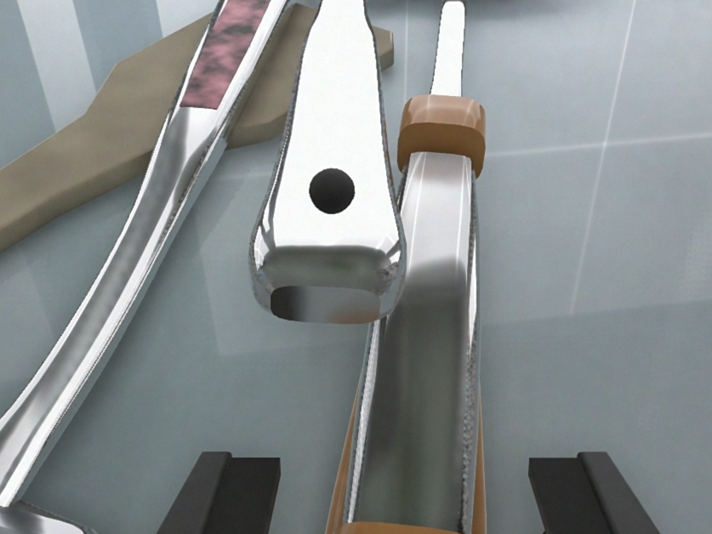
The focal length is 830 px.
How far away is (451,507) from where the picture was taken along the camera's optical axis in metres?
0.128

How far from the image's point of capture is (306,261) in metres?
0.128

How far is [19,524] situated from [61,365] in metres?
0.043

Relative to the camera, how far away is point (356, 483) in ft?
0.433

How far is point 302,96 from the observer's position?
0.595ft

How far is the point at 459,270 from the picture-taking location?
16.6 centimetres

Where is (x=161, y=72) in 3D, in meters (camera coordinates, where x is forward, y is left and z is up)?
(0.267, 0.062, 0.062)

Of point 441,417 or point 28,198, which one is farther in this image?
point 28,198

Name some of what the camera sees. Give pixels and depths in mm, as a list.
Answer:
- steel wok spatula (225, 76): 246 mm
- steel slotted turner (302, 258): 129 mm

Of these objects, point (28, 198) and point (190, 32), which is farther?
point (190, 32)

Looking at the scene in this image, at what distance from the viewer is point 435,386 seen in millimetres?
145

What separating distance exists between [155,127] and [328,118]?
0.087 meters

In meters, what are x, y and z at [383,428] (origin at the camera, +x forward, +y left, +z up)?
(0.138, -0.005, -0.027)

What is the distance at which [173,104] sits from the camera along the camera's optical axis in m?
0.238

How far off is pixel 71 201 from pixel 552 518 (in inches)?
6.20

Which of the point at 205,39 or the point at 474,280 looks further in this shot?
the point at 205,39

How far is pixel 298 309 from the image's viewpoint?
0.129 m
